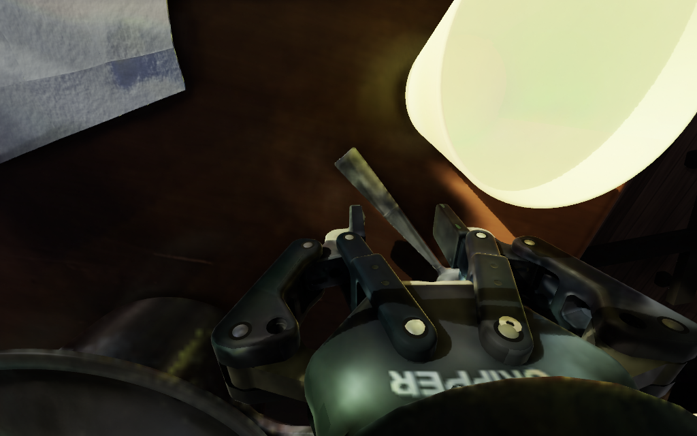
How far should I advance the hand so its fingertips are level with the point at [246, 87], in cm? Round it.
About 1 centimeter
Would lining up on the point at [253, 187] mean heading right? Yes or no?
No
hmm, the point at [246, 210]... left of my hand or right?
Left
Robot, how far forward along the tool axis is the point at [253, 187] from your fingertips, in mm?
About 7 millimeters
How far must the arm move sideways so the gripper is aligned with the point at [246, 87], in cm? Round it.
9 centimeters left
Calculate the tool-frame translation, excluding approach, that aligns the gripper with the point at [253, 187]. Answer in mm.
89 millimeters left, then 18 millimeters up
